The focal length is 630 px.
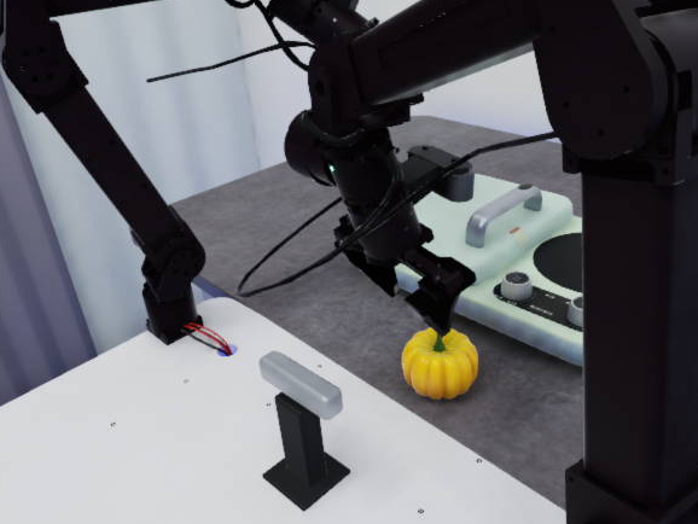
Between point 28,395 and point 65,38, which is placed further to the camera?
point 65,38

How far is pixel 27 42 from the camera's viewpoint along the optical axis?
575 millimetres

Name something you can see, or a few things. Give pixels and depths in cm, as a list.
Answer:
- yellow pumpkin (432, 368): 64.0 cm

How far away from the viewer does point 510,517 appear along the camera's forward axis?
536 millimetres

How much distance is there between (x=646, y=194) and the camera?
293mm

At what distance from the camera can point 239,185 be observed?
124.4 centimetres

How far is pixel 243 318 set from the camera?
832 mm

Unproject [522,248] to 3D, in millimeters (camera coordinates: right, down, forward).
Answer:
(218, -17, 800)

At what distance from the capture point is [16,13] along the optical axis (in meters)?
0.562

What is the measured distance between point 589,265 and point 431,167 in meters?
0.254

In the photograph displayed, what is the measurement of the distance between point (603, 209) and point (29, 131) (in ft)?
5.424

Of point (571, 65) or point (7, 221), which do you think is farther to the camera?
point (7, 221)

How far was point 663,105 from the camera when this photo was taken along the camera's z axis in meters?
0.265

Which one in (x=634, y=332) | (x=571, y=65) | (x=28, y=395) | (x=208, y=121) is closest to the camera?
(x=571, y=65)

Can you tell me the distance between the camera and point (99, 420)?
2.226 feet

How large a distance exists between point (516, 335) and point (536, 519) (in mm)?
225

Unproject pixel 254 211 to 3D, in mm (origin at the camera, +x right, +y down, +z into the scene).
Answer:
(-170, -89, 1127)

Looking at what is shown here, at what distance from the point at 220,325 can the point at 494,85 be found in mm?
874
